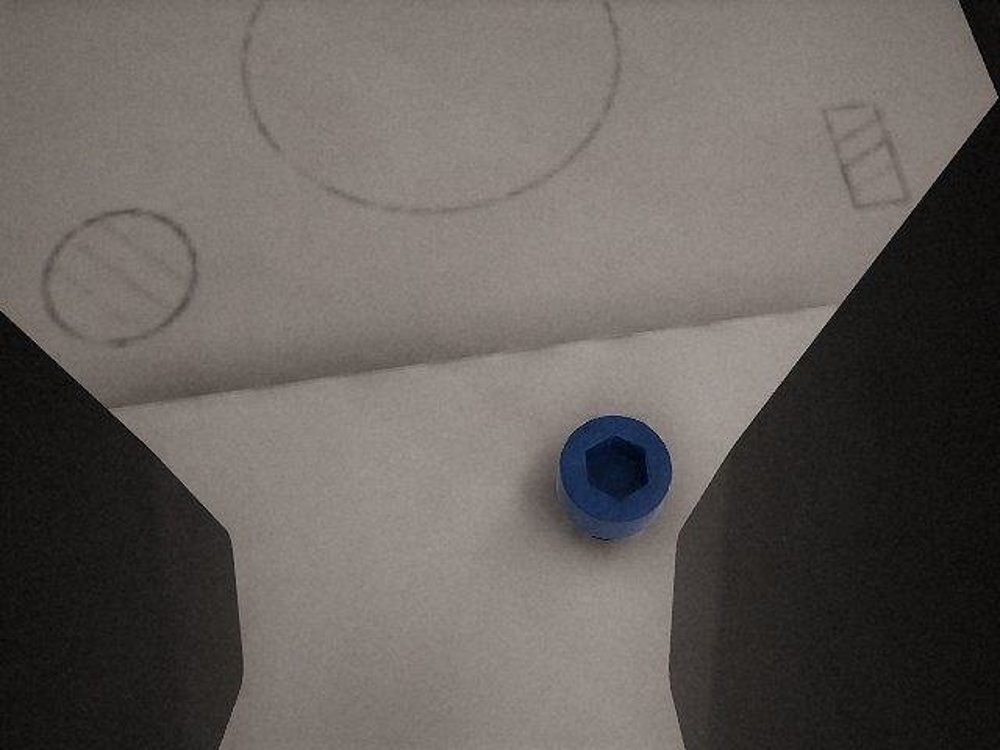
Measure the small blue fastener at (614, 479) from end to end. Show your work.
Actual size: about 1.4 cm
Endpoints: (614, 415), (614, 540)
Apparent size = 540 - 415 = 125 px
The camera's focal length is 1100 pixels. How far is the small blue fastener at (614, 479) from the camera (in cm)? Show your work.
Depth = focal length * actual size / apparent size = 1100 * 1.4 / 125 = 12.3 cm
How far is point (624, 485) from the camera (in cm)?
12.7
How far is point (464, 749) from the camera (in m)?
0.125
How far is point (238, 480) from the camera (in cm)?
13.8
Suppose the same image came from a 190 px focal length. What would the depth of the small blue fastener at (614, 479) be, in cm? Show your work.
Depth = focal length * actual size / apparent size = 190 * 1.4 / 125 = 2.1 cm
